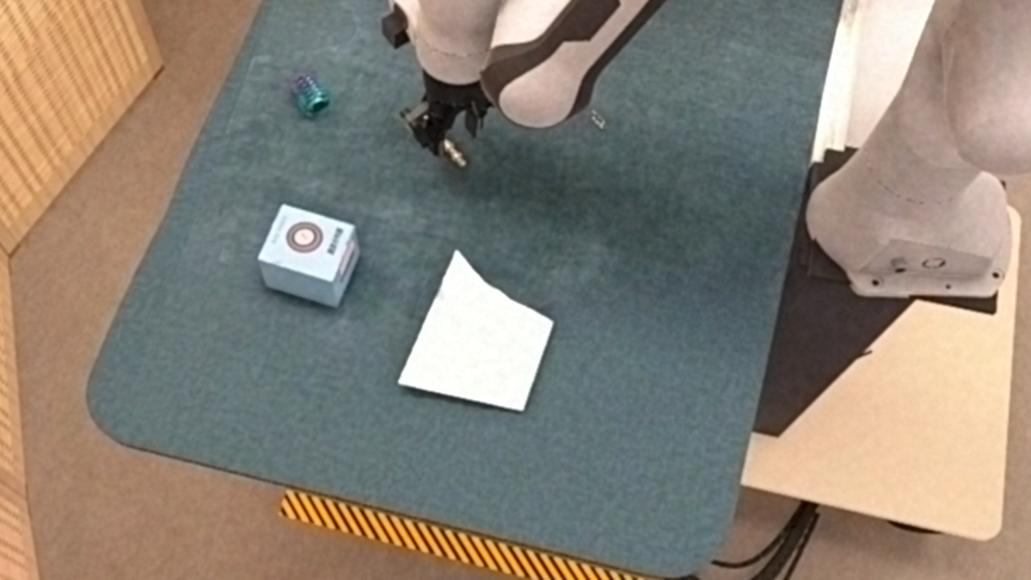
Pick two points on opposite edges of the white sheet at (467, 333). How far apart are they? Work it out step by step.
Real span ≈ 13.3 cm
Edges: (427, 316), (537, 365)
Span in the image = √((537 − 427)² + (365 − 316)²) = 120 px
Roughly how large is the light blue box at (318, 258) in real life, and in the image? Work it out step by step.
Real span ≈ 10.9 cm
Edges: (265, 242), (353, 269)
Span in the image = √((353 − 265)² + (269 − 242)²) = 92 px
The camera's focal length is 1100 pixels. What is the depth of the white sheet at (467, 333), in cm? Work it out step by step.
Depth = focal length × real span ÷ span in the image = 1100 × 13.3 ÷ 120 = 121.9 cm
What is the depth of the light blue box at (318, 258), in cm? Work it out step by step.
Depth = focal length × real span ÷ span in the image = 1100 × 10.9 ÷ 92 = 130.3 cm
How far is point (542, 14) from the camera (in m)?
0.96
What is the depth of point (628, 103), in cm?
133.2
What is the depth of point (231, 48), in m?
2.29
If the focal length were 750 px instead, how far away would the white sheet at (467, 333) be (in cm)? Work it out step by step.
Depth = focal length × real span ÷ span in the image = 750 × 13.3 ÷ 120 = 83.1 cm
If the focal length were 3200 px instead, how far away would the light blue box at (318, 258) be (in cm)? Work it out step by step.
Depth = focal length × real span ÷ span in the image = 3200 × 10.9 ÷ 92 = 379.1 cm
